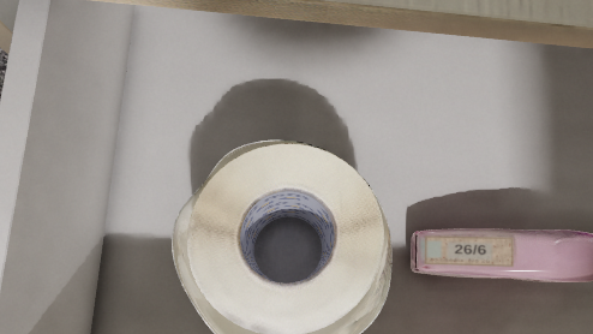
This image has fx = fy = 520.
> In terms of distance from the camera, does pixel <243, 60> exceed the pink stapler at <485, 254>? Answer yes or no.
Yes
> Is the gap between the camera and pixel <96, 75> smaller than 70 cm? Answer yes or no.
Yes
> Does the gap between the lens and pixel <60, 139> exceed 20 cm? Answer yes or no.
Yes
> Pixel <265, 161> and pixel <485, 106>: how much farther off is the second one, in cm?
Roughly 10.1 cm
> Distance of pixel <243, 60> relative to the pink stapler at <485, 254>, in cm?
Roughly 18.5 cm
